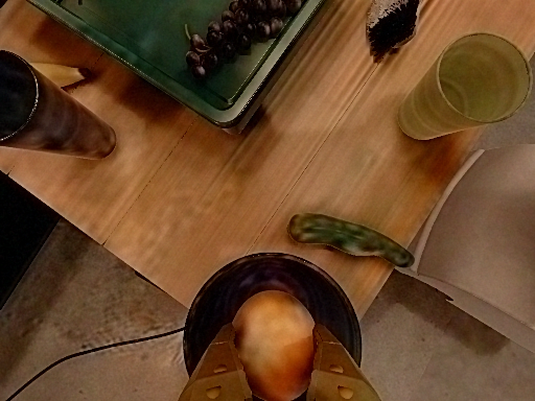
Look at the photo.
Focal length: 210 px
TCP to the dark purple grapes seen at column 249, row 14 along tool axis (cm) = 5.0
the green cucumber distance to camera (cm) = 21.6
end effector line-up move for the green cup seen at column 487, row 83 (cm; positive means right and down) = [21.8, -23.6]
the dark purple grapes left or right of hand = left
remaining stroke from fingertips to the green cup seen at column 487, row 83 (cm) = 1.9
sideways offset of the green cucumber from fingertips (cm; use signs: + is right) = 8.6
